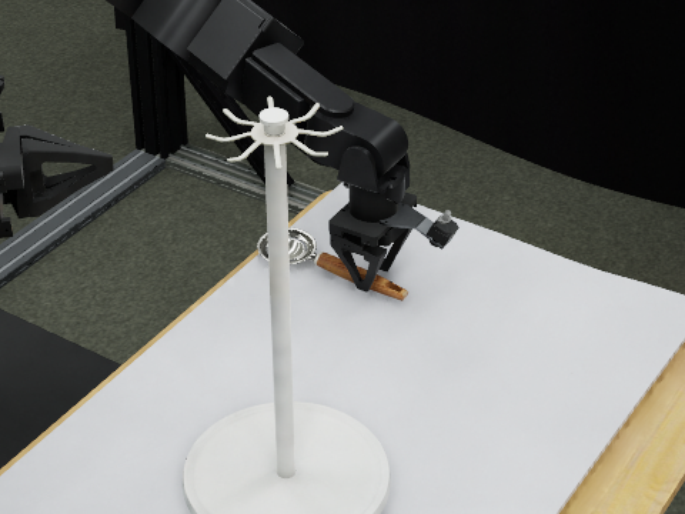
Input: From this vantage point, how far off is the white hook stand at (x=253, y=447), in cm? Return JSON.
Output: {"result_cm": 152}
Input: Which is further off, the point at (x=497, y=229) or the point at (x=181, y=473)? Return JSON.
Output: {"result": "point at (x=497, y=229)"}
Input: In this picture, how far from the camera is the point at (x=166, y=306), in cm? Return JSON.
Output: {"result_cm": 270}
